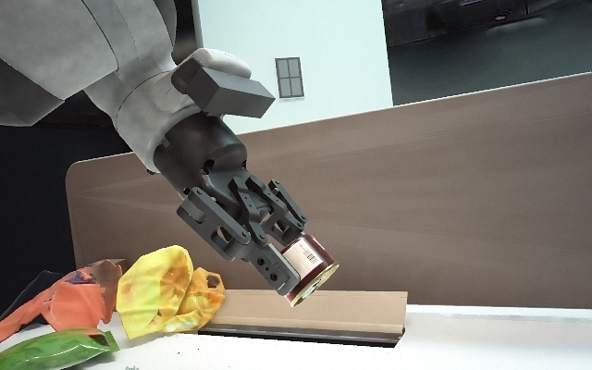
### What's the distance to the surface at (x=264, y=141) from the camera position?
85.1 centimeters

### Of the can at pixel (x=313, y=274) and the yellow bag at pixel (x=154, y=277), which is a longer way from the camera?
the yellow bag

### In three-dimensional space, how far apart are the yellow bag at pixel (x=154, y=277) and the can at pixel (x=313, y=274)?
51.3 centimeters

### How far would I have to move to get from the surface at (x=496, y=326) to the surface at (x=267, y=93) in a straight line?
47.8 centimeters

### Okay, how far behind the surface at (x=584, y=367) does the surface at (x=574, y=104) sit?
11.7 centimeters

### Which object, the surface at (x=449, y=267) or the surface at (x=267, y=93), has more distance to the camera?
the surface at (x=449, y=267)

### Out of the surface at (x=496, y=326) and the surface at (x=106, y=231), which one is the farther away?
the surface at (x=106, y=231)

